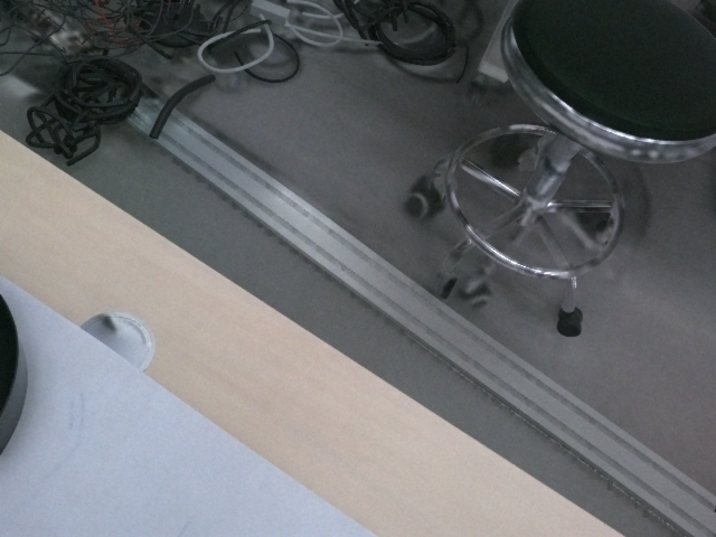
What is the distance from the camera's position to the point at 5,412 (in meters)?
0.361

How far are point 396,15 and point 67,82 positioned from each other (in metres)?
0.663

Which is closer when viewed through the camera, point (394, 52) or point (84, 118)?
point (84, 118)

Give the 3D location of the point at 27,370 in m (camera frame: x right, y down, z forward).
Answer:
(-0.179, 0.055, 0.400)

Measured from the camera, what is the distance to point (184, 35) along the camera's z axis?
140.2 cm

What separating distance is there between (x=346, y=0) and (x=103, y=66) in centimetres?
50.0

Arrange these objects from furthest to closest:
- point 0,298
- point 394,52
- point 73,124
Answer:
point 394,52, point 73,124, point 0,298

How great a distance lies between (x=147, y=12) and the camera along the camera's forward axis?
140.8 cm

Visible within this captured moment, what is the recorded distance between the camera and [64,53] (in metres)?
1.338

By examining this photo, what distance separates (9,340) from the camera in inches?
16.01

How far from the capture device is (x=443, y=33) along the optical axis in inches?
61.43

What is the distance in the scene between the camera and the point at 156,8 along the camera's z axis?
4.698 ft

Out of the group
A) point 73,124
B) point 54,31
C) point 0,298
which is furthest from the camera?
point 54,31

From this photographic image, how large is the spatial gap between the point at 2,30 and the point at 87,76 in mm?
227

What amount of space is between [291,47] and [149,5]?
0.282m

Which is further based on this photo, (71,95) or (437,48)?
(437,48)

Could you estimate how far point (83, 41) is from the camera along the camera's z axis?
1358 millimetres

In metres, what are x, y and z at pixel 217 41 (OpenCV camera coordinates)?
(-0.269, -0.433, 1.416)

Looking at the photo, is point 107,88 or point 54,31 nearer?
point 107,88

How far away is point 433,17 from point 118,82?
0.669 metres

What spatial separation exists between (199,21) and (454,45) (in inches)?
20.43

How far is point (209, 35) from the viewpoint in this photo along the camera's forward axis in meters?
1.427

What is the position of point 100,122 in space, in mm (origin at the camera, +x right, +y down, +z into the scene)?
(-439, -249, 1260)
